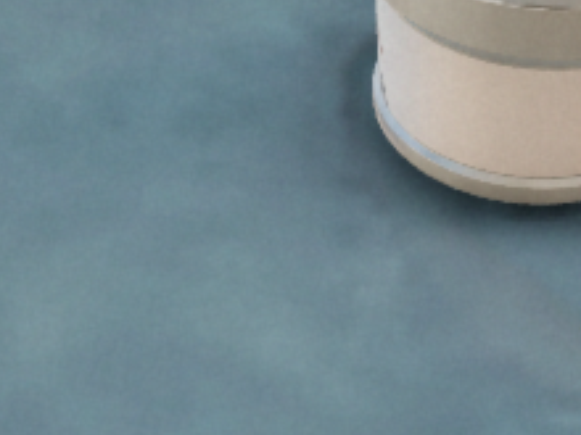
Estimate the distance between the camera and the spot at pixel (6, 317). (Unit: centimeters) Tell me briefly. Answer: Approximately 20.3 centimetres.
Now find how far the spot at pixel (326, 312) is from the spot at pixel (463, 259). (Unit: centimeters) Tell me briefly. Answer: Best guess: 2.1 centimetres.
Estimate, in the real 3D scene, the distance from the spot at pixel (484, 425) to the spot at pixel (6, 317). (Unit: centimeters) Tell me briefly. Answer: roughly 6.5 centimetres
